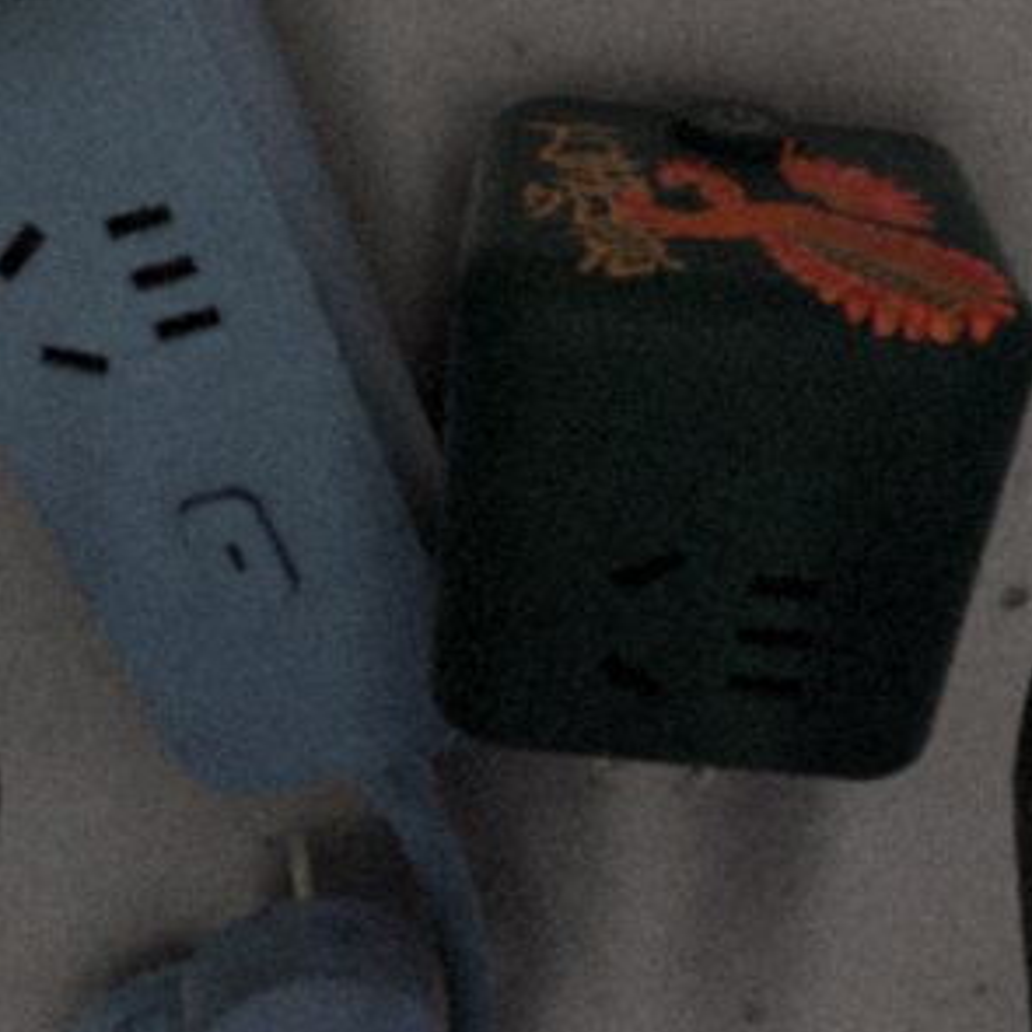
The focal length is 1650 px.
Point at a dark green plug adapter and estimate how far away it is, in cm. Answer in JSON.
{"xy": [743, 435], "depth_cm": 15.8}
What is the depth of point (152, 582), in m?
0.205
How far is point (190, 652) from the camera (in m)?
0.211
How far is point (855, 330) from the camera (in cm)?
15.3
